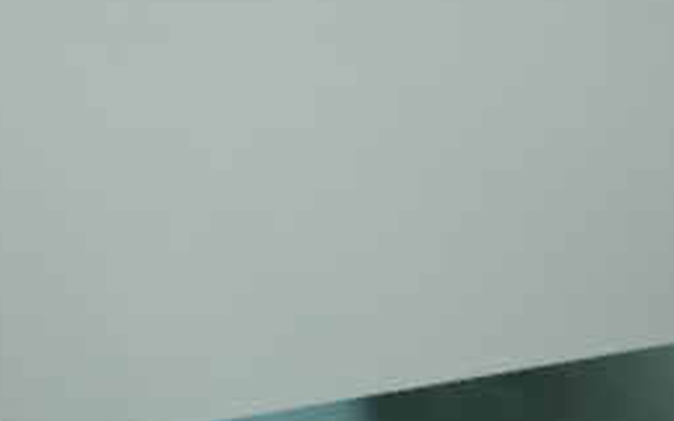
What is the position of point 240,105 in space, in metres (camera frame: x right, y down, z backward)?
(-0.091, -0.098, -0.899)

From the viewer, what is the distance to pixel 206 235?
3.138 ft

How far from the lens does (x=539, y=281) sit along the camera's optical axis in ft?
3.179

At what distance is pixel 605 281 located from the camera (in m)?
0.967

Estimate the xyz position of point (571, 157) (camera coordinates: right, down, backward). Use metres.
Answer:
(0.219, -0.049, -0.913)

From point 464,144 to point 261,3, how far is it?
228mm

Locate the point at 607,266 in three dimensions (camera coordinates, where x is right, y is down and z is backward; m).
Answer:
(0.268, 0.056, -0.960)

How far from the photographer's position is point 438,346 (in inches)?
39.54

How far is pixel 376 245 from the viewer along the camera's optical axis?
0.956 meters

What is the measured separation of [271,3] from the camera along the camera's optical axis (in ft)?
2.820

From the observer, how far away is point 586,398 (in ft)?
6.750

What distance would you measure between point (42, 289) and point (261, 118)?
0.304 meters

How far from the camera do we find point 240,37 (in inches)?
34.35

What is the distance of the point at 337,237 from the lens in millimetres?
954
